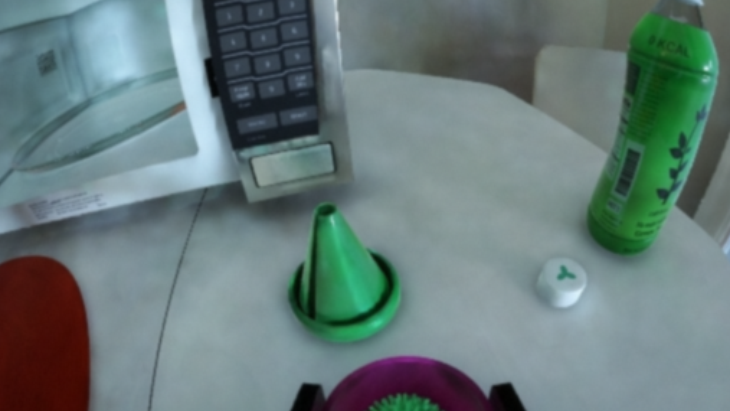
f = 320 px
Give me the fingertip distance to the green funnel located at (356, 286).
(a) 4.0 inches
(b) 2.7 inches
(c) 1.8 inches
b
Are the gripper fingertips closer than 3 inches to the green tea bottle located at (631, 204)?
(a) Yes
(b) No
b
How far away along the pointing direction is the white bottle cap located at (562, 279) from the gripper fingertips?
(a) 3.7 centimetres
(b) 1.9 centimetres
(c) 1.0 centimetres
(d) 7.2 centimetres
d
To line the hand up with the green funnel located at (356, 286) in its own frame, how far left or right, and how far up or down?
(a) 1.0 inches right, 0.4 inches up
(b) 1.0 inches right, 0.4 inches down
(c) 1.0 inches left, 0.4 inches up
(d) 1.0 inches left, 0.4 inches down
c
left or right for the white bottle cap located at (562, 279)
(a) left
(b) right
b
